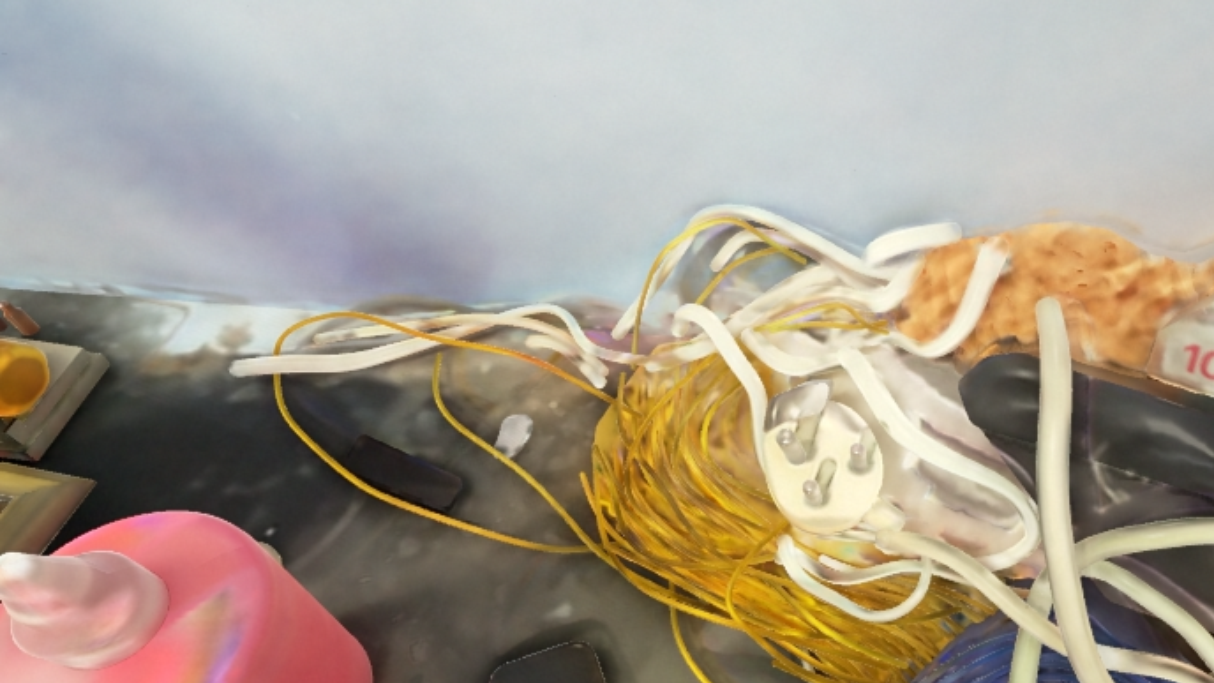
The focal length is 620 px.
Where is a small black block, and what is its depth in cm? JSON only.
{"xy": [417, 479], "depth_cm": 28.2}
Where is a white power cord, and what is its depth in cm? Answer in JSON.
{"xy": [840, 491], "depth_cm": 24.0}
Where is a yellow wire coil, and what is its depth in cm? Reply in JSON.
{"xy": [701, 419], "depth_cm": 29.0}
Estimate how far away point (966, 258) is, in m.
0.285
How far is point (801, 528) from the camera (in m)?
0.245
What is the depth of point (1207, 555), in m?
0.244
